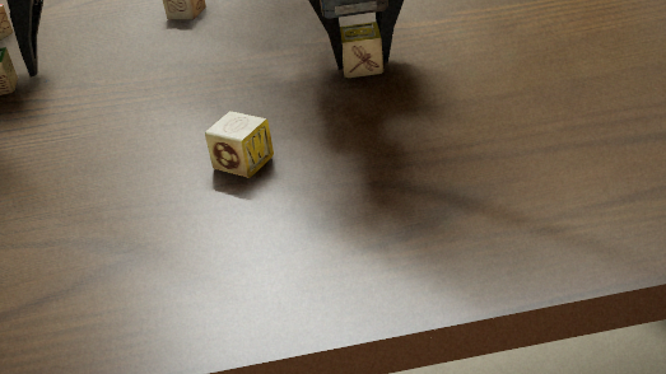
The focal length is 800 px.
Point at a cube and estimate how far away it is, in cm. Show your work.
Pixel: (368, 36)
Opposite edges: (360, 24), (364, 76)
Size in pixels = sqrt((364 - 360)^2 + (76 - 24)^2) = 52 px
True size ≈ 4.2 cm
Distance from the camera = focal length * true size / size in pixels = 800 * 4.2 / 52 = 64.6 cm
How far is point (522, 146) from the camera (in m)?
0.510
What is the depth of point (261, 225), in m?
0.484
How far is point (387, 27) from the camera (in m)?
0.592
